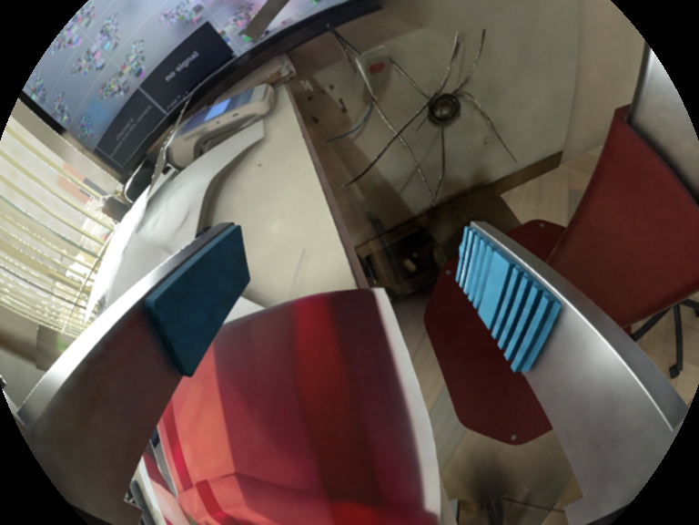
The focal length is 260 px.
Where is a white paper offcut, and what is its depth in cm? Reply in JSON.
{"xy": [130, 216], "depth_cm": 36.6}
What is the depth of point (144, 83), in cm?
27.8
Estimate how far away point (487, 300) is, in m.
0.063
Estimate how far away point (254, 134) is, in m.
0.268
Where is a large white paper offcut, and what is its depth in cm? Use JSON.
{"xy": [179, 204], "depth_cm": 24.5}
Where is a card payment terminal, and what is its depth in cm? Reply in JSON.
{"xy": [213, 122], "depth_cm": 27.2}
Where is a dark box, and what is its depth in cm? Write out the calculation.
Position in the image: (419, 254)
Endpoints: (374, 281), (440, 247)
Span in pixels = sqrt((440 - 374)^2 + (281 - 247)^2) = 74 px
Physical span: about 26.5 cm
Depth = focal length * physical span / span in pixels = 260 * 26.5 / 74 = 93.1 cm
